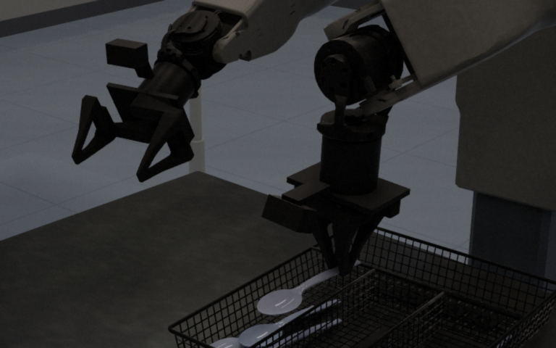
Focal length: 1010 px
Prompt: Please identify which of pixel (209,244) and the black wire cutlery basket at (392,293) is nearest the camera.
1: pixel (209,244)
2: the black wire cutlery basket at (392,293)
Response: 2: the black wire cutlery basket at (392,293)

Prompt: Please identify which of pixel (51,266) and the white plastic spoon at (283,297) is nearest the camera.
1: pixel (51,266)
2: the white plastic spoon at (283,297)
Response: 2: the white plastic spoon at (283,297)

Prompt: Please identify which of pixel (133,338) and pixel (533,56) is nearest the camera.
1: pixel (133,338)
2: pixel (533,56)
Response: 1: pixel (133,338)

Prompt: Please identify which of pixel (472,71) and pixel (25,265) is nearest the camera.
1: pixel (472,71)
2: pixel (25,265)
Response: 2: pixel (25,265)

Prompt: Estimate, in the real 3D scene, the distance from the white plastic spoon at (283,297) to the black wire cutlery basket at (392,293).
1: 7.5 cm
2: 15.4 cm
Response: 2: 15.4 cm

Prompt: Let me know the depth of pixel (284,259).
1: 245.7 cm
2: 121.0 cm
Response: 2: 121.0 cm

